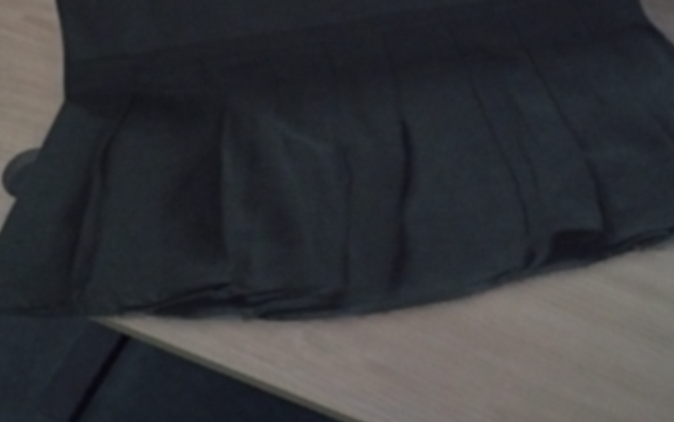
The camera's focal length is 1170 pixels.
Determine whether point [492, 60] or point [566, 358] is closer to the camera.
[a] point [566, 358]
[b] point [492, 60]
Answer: [a] point [566, 358]
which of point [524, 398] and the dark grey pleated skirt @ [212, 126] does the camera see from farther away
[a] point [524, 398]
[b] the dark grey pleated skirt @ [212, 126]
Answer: [b] the dark grey pleated skirt @ [212, 126]
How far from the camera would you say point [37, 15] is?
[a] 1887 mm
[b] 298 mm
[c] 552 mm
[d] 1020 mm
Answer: [d] 1020 mm
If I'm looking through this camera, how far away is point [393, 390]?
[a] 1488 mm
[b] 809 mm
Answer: [b] 809 mm
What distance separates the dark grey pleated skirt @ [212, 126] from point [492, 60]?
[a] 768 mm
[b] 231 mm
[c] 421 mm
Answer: [b] 231 mm
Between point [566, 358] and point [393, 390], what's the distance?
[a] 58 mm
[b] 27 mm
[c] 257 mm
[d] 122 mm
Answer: [d] 122 mm
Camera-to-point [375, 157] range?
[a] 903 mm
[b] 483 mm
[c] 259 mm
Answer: [a] 903 mm
